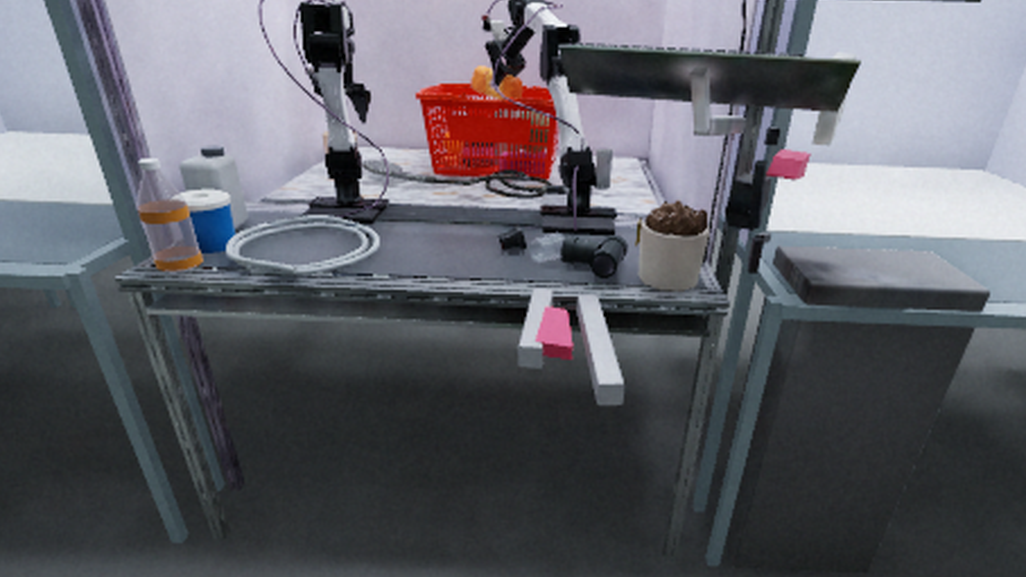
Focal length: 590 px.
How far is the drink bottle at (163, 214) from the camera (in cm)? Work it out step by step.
Physical size ≈ 19.5 cm
Edge pixels: (151, 170), (180, 271)
Apparent size = sqrt((180 - 151)^2 + (271 - 170)^2) = 105 px
Depth = focal length * physical size / apparent size = 590 * 19.5 / 105 = 109.6 cm
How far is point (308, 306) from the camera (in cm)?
124.1
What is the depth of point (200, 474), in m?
1.444
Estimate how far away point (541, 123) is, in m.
1.842
